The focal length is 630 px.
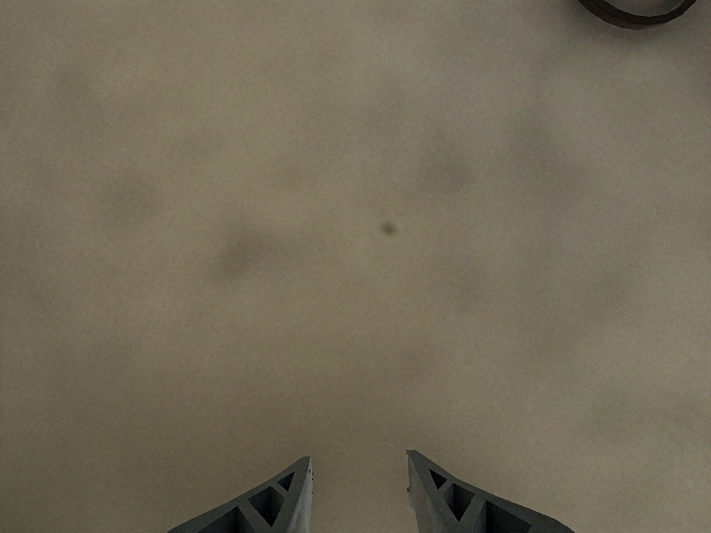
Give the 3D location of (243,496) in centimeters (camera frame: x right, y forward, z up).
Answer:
(-1.7, 9.6, -3.5)

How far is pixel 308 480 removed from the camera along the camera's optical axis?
10.8 centimetres

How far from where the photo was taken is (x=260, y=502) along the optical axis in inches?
3.86

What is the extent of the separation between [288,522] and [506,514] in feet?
0.10

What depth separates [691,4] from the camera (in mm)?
136

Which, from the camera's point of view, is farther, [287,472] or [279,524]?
[287,472]

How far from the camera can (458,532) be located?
3.13 inches

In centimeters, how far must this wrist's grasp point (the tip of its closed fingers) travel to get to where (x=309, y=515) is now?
1.6

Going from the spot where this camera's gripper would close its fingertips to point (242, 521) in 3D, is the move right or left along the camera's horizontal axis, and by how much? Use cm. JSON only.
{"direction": "left", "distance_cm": 1.7}

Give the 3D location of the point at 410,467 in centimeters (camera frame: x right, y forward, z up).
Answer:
(1.0, 11.4, -3.7)

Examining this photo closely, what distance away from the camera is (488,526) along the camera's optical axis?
9.2 cm

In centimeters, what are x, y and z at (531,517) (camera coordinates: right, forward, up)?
(2.3, 8.3, -3.3)

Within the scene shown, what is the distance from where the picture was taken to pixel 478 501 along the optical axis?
92 millimetres

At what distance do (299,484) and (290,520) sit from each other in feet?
0.05

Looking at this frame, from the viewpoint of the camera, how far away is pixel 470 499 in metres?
0.10

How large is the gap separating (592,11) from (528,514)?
10.9 cm

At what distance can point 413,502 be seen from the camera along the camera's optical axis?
111 millimetres

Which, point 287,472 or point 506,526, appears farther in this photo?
point 287,472

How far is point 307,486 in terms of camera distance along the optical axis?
105 mm

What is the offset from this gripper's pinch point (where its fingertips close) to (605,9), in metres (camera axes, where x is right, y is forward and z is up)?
(0.053, 0.014, 0.099)

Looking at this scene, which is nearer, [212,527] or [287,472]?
[212,527]
